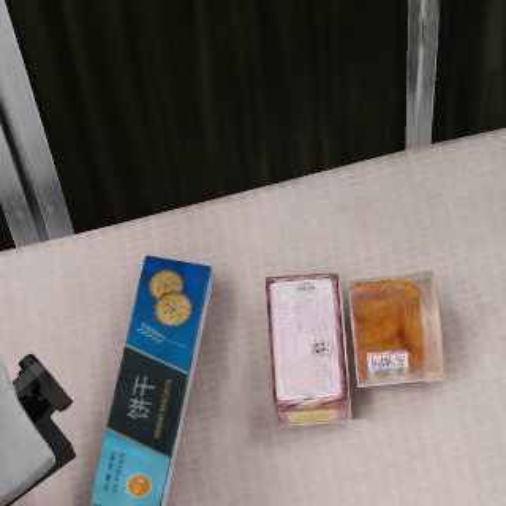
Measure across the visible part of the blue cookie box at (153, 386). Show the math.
True span ≈ 5.4 cm
Edge pixels: (117, 378), (189, 394)
Span in pixels = √((189 − 117)² + (394 − 378)²) = 74 px
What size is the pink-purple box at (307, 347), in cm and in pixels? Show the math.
True span ≈ 11.1 cm
Edge pixels: (302, 275), (313, 423)
Span in pixels = √((313 − 302)² + (423 − 275)²) = 148 px
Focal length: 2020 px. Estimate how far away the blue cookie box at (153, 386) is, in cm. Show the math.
Distance = focal length × true span / span in pixels = 2020 × 5.4 / 74 = 147.4 cm
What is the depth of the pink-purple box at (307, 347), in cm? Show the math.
Distance = focal length × true span / span in pixels = 2020 × 11.1 / 148 = 151.5 cm
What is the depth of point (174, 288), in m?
1.509
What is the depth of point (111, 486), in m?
1.443
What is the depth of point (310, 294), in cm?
151.0
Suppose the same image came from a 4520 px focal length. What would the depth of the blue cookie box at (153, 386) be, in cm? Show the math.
Distance = focal length × true span / span in pixels = 4520 × 5.4 / 74 = 329.8 cm
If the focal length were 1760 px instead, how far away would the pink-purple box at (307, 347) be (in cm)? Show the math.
Distance = focal length × true span / span in pixels = 1760 × 11.1 / 148 = 132.0 cm
